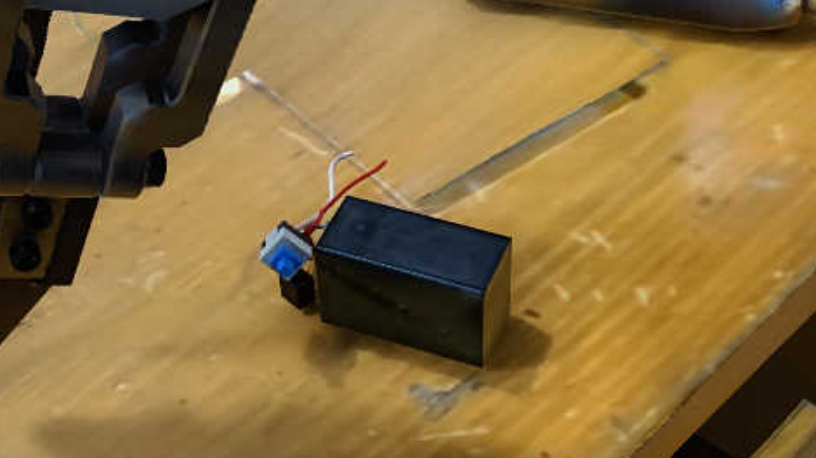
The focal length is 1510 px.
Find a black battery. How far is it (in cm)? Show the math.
Pixel: (424, 290)
Opposite edges: (313, 217), (499, 332)
Size in the image = √((499 − 313)² + (332 − 217)²) = 219 px
True size ≈ 4.8 cm
Depth = focal length × true size / size in the image = 1510 × 4.8 / 219 = 33.1 cm
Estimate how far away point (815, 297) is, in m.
0.352
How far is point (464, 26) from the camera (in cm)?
41.5
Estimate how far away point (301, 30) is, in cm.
41.8
